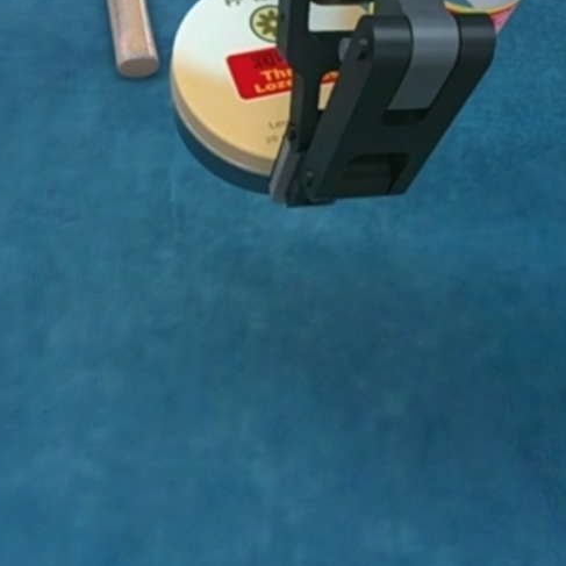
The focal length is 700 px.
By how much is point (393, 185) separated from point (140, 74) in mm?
323

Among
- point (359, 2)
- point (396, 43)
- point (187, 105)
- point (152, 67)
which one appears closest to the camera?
point (396, 43)

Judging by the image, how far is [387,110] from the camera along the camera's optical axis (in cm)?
15.1

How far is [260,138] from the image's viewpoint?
0.218 metres

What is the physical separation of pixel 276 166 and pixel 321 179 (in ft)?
0.169

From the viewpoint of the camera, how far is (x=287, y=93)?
226 millimetres

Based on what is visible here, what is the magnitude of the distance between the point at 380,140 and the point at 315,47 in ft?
0.111

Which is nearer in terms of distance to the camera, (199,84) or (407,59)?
(407,59)

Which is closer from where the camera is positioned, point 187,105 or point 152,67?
point 187,105

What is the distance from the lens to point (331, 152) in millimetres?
158

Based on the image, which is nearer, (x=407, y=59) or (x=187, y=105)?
(x=407, y=59)

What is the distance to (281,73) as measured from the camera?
22.9 cm

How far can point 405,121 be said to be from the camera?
0.495 ft

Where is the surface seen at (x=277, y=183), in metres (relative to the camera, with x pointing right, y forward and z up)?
(-0.002, 0.217, 0.032)

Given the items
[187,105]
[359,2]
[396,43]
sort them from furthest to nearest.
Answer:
[187,105]
[359,2]
[396,43]

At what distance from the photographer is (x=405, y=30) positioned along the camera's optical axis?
0.129 meters

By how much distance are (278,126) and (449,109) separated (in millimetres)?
83

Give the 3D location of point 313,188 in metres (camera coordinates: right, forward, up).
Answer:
(0.007, 0.174, 0.024)

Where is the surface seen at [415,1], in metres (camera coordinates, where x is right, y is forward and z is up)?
(0.025, 0.134, 0.055)

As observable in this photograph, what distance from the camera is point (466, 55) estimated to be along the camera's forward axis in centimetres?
13.3

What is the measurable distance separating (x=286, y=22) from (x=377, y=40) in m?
0.047

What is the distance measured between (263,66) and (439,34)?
107mm

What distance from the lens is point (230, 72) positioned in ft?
0.740
